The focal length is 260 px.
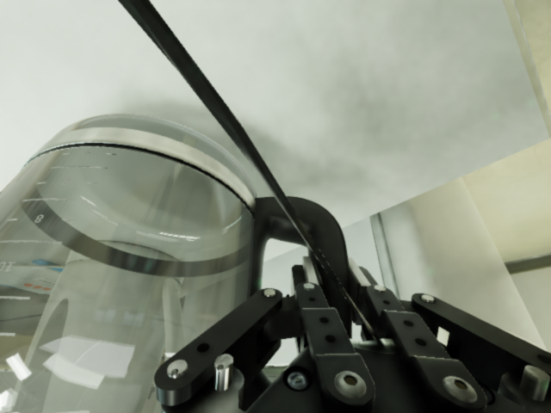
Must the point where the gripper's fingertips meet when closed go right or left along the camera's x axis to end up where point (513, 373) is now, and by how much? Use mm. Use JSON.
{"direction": "right", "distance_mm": 44}

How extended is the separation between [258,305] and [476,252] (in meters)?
0.375

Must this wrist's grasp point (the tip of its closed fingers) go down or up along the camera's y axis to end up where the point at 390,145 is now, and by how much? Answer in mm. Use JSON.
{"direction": "up", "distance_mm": 87}

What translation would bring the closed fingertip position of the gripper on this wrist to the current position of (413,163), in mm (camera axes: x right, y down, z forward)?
(78, -77, 42)

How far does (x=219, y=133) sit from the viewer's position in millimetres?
187

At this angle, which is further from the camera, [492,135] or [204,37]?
[492,135]

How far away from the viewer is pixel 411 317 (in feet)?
0.299

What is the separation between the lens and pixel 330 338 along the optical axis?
7.9 cm

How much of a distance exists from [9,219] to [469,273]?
0.380m

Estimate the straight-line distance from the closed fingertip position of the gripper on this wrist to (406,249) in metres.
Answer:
0.129

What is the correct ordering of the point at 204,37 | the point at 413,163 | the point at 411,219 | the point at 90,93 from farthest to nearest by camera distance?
the point at 411,219
the point at 413,163
the point at 90,93
the point at 204,37

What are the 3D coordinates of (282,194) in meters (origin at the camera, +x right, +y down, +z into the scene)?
(0.002, -0.003, 0.066)

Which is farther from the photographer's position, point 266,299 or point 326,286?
point 326,286

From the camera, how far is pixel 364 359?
8.0 centimetres

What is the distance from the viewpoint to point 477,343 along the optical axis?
9.2 cm

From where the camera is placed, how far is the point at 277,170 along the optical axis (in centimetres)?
21.8

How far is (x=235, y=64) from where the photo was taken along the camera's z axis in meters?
0.146

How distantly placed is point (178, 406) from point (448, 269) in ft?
0.899

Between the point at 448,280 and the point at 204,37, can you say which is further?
the point at 448,280

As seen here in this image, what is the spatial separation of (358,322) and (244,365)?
0.205ft

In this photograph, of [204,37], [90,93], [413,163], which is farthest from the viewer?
[413,163]

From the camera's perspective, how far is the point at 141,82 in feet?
0.511

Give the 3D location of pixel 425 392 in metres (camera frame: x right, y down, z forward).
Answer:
(0.037, 0.046, 0.063)

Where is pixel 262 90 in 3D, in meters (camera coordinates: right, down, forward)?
(-0.008, -0.071, 0.158)

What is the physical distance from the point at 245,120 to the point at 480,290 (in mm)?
316

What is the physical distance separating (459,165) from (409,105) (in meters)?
0.082

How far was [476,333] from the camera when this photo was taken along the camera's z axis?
0.093 metres
